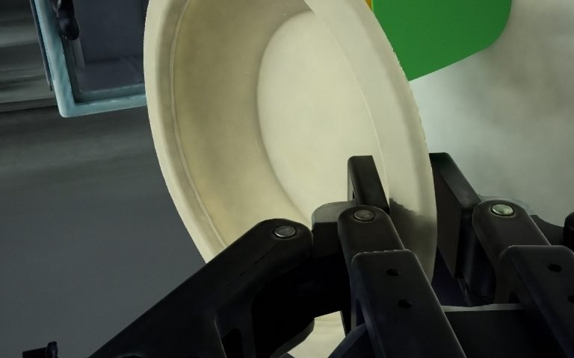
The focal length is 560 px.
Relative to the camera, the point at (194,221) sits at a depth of 0.249 metres.
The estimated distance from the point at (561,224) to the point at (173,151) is 0.178 metres.
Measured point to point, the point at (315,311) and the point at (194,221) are 0.132 metres apart.
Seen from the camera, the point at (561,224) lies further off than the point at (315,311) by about 0.125 metres.
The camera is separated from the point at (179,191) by 0.250 metres.
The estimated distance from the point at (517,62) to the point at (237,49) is 0.129 metres.
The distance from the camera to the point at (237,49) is 0.232 metres.
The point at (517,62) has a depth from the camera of 0.257 metres.
